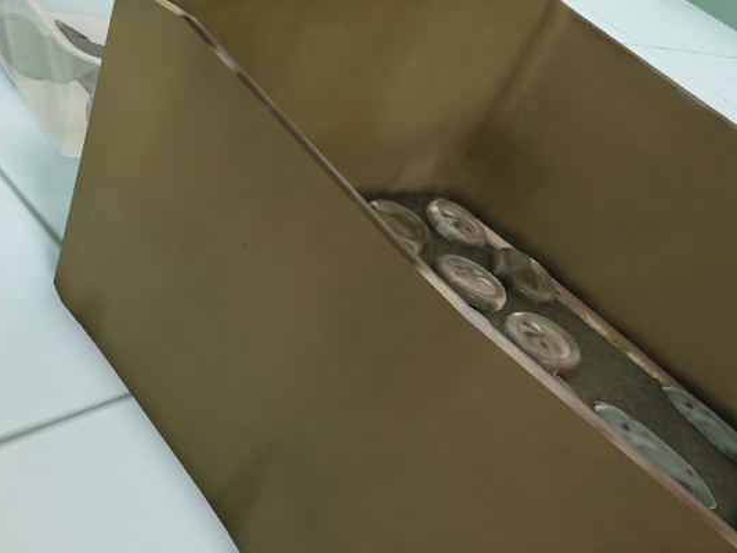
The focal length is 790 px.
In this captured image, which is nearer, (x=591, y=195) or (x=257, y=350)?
(x=257, y=350)

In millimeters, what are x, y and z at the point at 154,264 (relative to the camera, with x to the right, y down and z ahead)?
(-66, -4, 242)

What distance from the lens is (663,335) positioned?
0.438 m

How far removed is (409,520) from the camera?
0.616 ft

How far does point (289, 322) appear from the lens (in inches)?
8.13

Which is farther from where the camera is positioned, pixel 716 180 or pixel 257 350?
pixel 716 180

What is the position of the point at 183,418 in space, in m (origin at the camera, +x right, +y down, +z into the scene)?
(-0.058, 0.044, 0.244)

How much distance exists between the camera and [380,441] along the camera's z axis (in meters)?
0.187

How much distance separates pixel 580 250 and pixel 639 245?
3.4 cm

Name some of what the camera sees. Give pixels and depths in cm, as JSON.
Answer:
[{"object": "round disc", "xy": [515, 274], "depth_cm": 44.0}]

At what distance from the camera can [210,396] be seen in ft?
0.765

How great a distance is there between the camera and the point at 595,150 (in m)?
0.438

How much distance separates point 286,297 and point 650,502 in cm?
10.0

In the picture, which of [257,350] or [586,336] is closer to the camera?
[257,350]

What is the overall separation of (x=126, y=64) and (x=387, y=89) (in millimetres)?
170

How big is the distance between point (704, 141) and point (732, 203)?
0.035 m

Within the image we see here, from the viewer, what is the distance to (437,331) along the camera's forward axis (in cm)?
17.2

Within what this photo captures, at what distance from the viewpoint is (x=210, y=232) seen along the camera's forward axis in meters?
0.222
